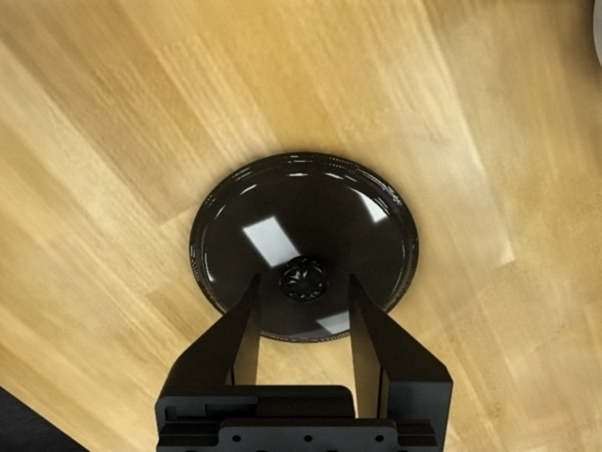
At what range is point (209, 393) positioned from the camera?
131 millimetres

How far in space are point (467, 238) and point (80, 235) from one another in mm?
209

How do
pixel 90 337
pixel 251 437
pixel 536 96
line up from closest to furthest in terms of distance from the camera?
1. pixel 251 437
2. pixel 536 96
3. pixel 90 337

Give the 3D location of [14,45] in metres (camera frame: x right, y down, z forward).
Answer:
(-0.122, -0.076, 0.184)

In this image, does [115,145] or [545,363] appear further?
[545,363]

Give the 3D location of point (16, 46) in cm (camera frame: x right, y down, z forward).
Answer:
(-12.1, -7.6, 18.4)

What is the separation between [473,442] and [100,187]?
316mm

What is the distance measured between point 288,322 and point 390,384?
0.118 meters

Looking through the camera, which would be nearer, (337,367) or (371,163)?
(371,163)

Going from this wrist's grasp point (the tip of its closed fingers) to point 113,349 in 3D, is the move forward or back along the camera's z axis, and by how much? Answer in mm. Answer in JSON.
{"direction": "forward", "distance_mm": 67}

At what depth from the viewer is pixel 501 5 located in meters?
0.175

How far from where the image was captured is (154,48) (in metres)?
0.184

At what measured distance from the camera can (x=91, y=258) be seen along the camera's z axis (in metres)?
0.241

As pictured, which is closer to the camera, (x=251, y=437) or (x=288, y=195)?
(x=251, y=437)

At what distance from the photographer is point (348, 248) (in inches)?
8.72

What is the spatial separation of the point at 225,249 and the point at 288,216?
0.039 metres

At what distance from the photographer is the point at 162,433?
0.126 metres

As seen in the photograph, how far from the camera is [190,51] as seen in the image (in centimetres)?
18.4

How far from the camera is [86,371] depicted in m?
0.290

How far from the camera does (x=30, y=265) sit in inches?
9.61

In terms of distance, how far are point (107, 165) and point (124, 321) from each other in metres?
0.104

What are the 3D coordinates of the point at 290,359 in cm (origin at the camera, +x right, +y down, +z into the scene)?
(-0.7, 8.7, 28.3)

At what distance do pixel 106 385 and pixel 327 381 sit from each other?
0.496ft

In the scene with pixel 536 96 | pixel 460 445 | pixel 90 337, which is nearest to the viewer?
pixel 536 96

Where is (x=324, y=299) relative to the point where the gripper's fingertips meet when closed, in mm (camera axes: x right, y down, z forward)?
(11, 12, 27)

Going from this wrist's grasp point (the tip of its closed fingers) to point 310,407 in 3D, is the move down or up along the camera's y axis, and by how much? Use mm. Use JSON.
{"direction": "down", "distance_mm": 25}

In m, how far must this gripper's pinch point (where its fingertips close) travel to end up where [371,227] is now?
0.044
